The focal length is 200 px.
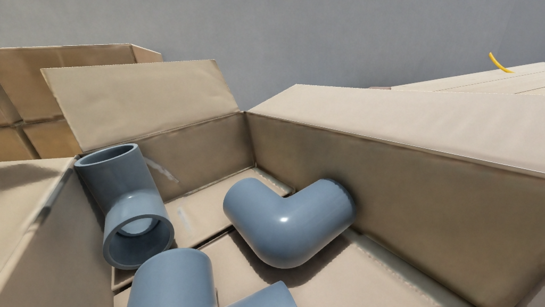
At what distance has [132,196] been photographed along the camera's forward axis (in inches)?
3.84

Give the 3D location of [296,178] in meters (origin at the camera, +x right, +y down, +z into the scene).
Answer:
(0.015, 0.016, 0.129)

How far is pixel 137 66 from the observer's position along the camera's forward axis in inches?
5.24

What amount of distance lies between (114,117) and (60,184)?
0.180 ft

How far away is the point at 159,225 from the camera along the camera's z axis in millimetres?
108

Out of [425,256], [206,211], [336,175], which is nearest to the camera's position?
[425,256]

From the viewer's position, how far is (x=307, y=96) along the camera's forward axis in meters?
0.14

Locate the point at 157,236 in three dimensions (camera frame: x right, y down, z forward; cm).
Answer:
(-5.8, 4.2, 10.3)

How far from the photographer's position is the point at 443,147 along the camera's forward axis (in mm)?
61

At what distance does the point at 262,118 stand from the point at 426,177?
0.10 metres

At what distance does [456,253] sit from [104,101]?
17.7cm

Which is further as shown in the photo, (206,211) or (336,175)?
(206,211)

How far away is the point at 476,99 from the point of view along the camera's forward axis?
0.272ft

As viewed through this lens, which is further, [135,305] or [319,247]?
[319,247]

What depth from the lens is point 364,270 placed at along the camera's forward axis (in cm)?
8.3

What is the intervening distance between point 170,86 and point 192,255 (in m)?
0.11

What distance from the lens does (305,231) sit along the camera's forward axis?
77mm

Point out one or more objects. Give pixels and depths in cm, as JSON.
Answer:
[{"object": "gray elbow fitting", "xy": [295, 221], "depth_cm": 7.8}]
